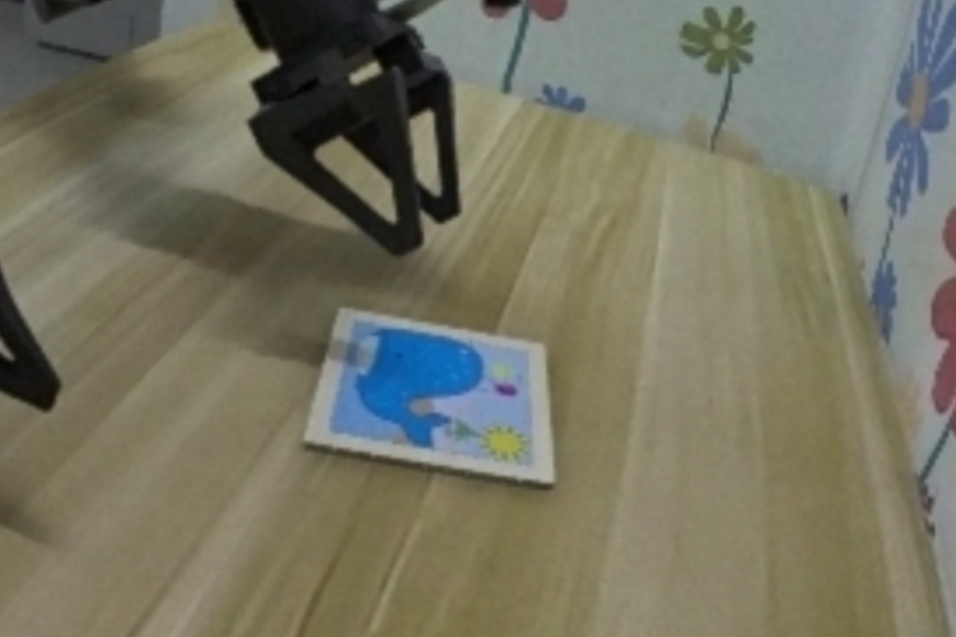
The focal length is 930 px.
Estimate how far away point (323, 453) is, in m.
0.39
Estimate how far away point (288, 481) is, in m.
0.37
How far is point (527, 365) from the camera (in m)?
0.47
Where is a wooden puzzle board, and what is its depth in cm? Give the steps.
Location: (442, 460)
Endpoints: (318, 378), (549, 420)
Apparent size = sqrt((549 - 318)^2 + (420 - 378)^2) = 235 px
True size: about 10.9 cm
Distance = focal length * true size / apparent size = 930 * 10.9 / 235 = 43.1 cm
